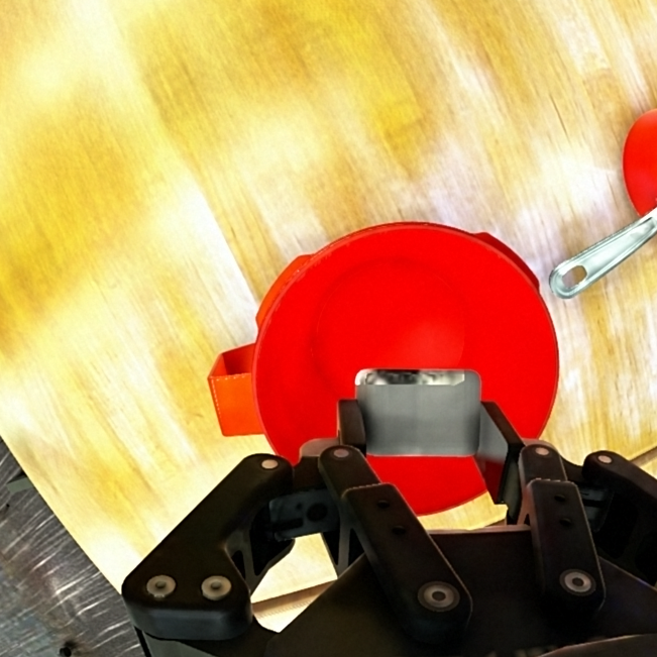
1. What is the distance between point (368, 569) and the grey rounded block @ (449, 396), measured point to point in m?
0.083
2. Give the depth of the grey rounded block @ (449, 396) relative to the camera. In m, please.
0.153
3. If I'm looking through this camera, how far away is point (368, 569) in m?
0.081
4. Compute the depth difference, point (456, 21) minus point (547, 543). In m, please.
0.153
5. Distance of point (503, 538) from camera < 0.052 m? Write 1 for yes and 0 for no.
0
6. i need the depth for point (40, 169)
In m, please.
0.252
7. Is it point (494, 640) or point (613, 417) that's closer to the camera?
point (494, 640)
